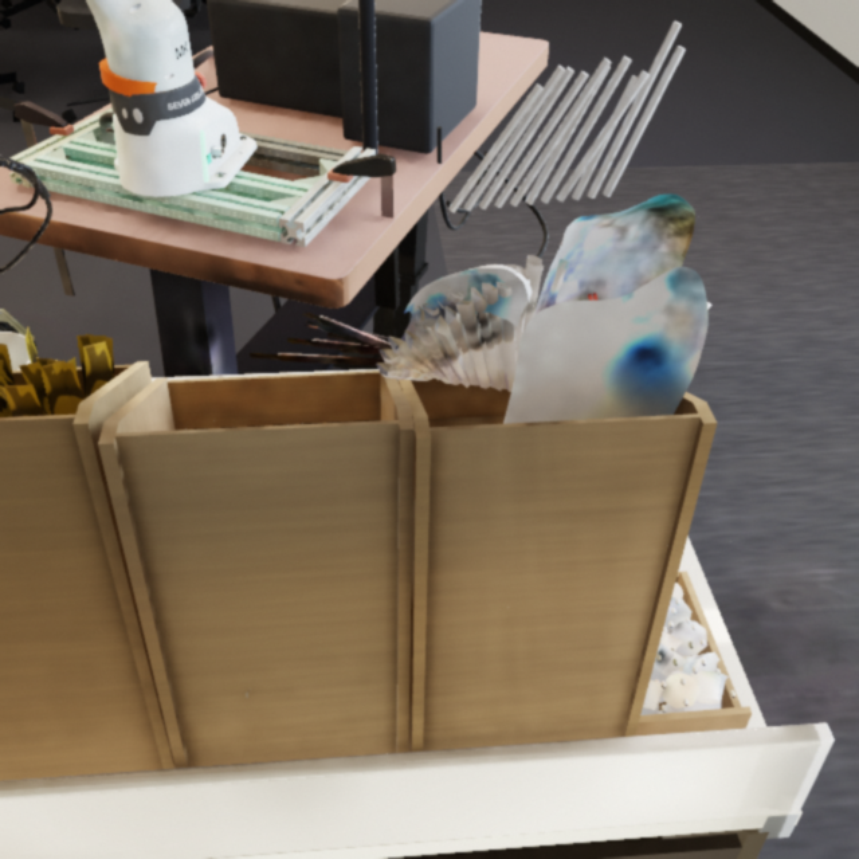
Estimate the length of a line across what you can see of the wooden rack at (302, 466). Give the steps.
Real size ≈ 16.4 cm
Opposite edges: (128, 574), (411, 564)
Size in the image = √((411 − 128)² + (574 − 564)²) = 283 px
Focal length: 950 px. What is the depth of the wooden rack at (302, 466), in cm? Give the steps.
Distance from the camera = focal length × real size ÷ size in the image = 950 × 16.4 ÷ 283 = 55.1 cm
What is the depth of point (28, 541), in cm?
55.5
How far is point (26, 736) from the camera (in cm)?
66.8
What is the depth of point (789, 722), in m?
1.805
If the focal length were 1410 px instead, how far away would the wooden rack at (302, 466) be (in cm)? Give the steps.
Distance from the camera = focal length × real size ÷ size in the image = 1410 × 16.4 ÷ 283 = 81.7 cm
